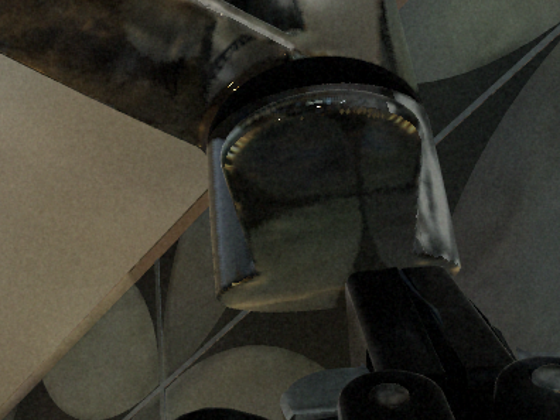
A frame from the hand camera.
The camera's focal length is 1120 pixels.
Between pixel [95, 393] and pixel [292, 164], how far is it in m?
0.315 m
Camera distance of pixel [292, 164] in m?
0.170 m
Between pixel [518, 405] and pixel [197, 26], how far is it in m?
0.137 m
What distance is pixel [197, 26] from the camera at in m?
0.236 m
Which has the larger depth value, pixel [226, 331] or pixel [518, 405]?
pixel [226, 331]
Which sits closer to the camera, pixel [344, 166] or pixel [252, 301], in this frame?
pixel [344, 166]
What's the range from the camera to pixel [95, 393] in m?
0.463 m
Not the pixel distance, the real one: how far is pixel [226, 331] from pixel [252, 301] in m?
0.149 m
